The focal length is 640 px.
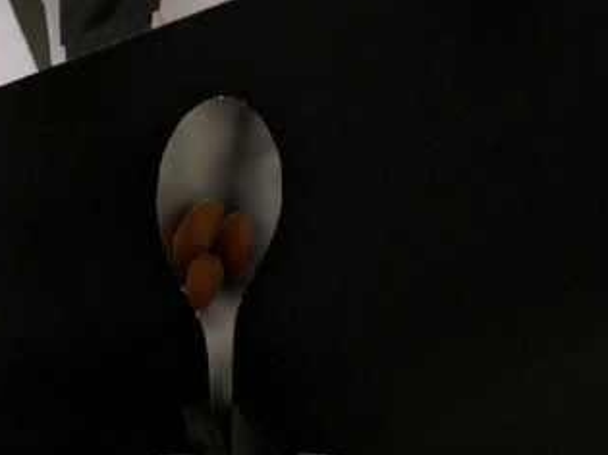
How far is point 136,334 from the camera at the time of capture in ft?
0.558

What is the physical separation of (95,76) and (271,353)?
94 millimetres

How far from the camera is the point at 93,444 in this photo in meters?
0.159

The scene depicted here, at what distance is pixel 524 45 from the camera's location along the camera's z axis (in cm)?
22.8

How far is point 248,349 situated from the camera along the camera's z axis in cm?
18.0

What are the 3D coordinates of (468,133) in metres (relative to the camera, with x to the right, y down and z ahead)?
(0.044, -0.025, 0.216)

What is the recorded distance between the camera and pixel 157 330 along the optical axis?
172 millimetres

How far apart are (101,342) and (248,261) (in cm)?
4.6

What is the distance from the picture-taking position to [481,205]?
212 mm

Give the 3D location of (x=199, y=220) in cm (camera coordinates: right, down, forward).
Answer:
(-2.8, -0.2, 16.9)

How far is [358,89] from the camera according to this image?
20.8 cm

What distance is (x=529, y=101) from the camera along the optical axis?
22.5 centimetres

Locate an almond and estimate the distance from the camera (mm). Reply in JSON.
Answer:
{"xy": [186, 245], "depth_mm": 167}

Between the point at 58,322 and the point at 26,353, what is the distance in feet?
0.041
